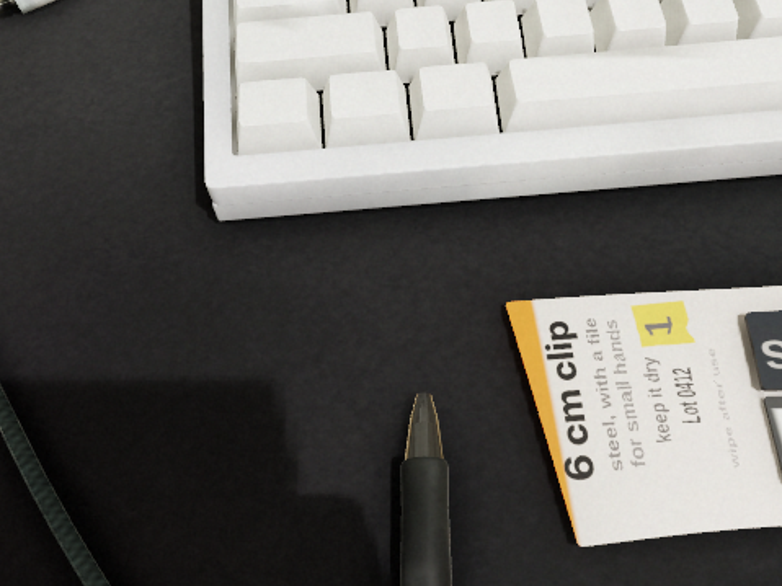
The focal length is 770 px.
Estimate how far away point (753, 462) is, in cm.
17.8
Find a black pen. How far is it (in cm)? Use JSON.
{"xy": [423, 457], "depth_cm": 17.7}
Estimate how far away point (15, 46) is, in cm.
25.3
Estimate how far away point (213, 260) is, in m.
0.215
